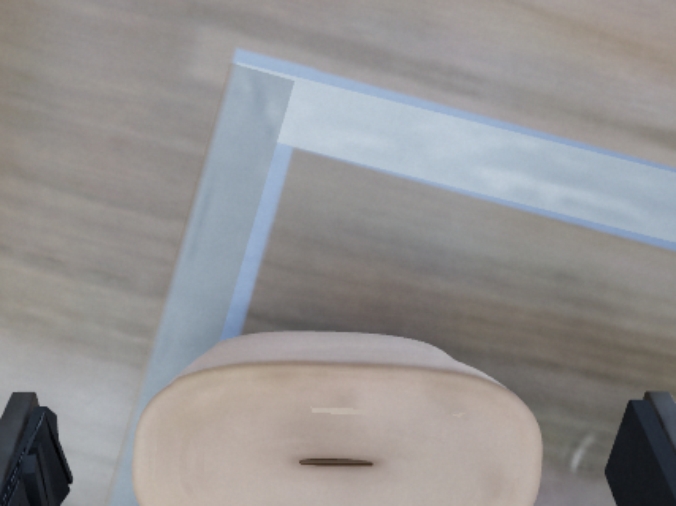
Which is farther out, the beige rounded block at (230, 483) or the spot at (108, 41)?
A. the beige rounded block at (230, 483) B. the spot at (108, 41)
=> B.
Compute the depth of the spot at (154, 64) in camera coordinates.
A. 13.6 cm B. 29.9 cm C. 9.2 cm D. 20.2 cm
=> D.
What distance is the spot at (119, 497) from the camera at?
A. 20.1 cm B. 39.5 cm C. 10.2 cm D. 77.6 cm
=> A.
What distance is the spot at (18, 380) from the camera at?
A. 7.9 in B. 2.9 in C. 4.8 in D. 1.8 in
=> A.
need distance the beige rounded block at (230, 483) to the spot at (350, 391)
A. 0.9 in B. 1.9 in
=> A.
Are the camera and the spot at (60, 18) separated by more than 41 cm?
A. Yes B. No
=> B.
